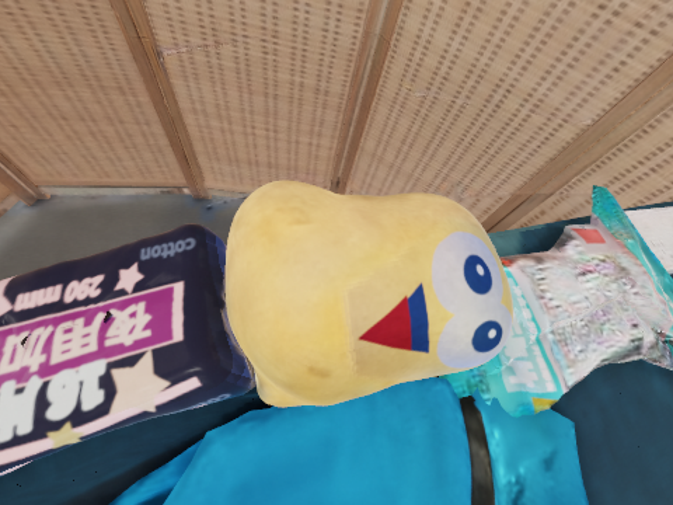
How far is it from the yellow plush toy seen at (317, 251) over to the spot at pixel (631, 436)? It comes to 0.290 metres.
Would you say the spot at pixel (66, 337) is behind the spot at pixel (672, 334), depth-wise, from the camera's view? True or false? false
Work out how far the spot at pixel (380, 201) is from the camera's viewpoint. 0.151 metres from the camera.
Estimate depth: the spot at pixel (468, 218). I'd estimate 0.157 metres.
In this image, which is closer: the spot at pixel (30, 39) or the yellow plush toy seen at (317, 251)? The yellow plush toy seen at (317, 251) is closer.
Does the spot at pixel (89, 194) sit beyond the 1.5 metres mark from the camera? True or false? false
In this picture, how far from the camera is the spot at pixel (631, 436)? Around 0.209 metres.
